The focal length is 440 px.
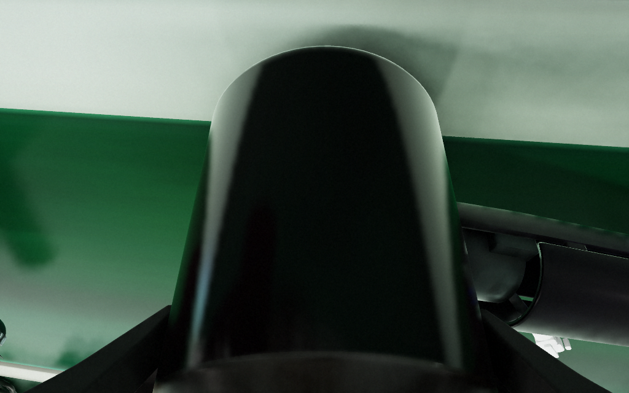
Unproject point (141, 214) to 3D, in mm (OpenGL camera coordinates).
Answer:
(-94, -10, -239)

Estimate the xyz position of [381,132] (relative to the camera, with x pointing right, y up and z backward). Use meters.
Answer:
(0.015, 0.015, -0.102)

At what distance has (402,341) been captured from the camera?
0.236 ft

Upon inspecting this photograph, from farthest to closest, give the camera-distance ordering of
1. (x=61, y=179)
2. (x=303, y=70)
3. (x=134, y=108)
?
1. (x=61, y=179)
2. (x=134, y=108)
3. (x=303, y=70)

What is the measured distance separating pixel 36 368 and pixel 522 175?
59.8cm

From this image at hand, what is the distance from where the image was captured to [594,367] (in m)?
0.297

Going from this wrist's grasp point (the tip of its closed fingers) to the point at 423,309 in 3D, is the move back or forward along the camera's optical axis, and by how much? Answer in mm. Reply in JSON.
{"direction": "back", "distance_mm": 36}

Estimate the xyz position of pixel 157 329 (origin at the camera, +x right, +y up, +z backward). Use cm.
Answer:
(-3.5, -2.9, -9.7)

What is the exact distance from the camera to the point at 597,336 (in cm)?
13.2

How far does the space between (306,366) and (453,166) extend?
5.05 inches

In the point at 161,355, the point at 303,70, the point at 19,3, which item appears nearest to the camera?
the point at 161,355

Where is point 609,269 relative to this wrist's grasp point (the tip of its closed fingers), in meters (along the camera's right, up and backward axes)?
(0.082, 0.013, -0.012)

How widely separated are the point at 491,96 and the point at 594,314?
72mm

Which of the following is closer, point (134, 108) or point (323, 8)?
point (323, 8)

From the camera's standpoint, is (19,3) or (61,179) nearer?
(19,3)

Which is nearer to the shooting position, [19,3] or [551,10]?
[551,10]

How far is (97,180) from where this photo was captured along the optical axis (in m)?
0.222

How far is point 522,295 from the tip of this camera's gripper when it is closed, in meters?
0.082

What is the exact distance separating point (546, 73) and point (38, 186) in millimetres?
242

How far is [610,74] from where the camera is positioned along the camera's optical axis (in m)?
0.132

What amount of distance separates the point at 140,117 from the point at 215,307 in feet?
0.421

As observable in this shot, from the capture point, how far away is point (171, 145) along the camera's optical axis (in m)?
0.193

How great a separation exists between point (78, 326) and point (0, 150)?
239 millimetres

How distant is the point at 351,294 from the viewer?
0.246ft

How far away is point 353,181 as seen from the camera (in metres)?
0.090

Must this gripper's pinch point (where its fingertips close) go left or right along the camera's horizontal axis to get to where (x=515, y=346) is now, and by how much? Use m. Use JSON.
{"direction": "right", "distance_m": 0.037}

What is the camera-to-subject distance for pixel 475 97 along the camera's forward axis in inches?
5.73
